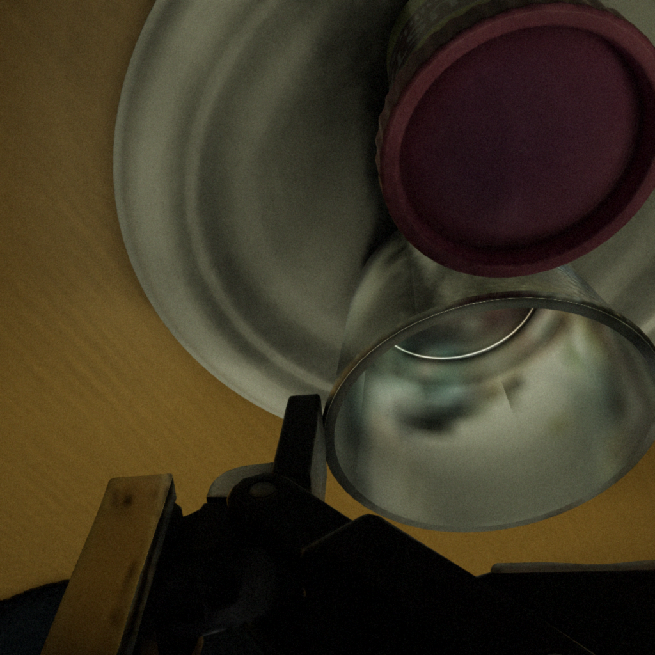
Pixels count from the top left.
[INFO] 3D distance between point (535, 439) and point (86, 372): 5.6 inches.
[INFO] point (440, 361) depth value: 8.7 inches.
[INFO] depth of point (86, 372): 8.9 inches.
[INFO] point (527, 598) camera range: 3.6 inches.
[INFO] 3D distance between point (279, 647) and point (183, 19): 4.7 inches.
